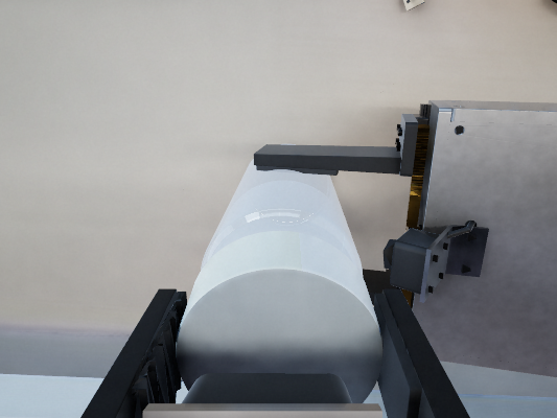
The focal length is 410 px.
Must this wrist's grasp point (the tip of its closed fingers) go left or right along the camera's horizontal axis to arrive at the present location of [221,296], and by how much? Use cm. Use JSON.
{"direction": "left", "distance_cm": 1.8}

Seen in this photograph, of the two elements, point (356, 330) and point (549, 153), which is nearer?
point (356, 330)

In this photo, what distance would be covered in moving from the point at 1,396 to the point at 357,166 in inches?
10.58

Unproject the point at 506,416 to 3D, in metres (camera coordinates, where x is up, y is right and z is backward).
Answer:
(-0.137, 0.151, -0.267)

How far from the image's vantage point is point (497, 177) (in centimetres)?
19.3

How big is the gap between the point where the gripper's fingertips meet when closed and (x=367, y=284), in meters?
0.108

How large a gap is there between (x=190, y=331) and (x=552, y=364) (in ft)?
0.664

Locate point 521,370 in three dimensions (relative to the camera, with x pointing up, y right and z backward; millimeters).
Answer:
(-90, 135, -224)

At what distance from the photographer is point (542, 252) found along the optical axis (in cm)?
20.0

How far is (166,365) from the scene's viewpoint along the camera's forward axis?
0.410 ft

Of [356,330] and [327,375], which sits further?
[356,330]

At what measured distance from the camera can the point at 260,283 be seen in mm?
123

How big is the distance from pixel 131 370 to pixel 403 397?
0.240ft

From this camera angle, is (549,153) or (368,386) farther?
(549,153)

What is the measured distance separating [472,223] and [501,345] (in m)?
0.074

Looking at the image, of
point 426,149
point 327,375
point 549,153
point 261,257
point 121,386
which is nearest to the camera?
point 327,375

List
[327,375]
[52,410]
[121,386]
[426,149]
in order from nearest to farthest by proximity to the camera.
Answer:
[327,375] → [121,386] → [426,149] → [52,410]

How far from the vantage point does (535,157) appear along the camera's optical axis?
0.611ft

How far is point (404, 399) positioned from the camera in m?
0.108

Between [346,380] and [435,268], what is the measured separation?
3.19 inches

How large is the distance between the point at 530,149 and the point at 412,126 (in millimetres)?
54

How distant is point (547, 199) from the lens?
191mm

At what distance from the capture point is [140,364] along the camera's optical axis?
0.365ft

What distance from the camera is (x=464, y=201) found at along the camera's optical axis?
20.0 centimetres

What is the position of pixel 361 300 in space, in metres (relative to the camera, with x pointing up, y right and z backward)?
(-0.028, 0.026, -0.126)

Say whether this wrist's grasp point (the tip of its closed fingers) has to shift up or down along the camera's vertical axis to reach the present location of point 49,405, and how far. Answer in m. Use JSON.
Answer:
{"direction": "down", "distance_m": 0.083}

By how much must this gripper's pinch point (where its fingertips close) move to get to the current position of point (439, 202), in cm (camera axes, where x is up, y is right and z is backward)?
(4.6, 8.0, -5.2)
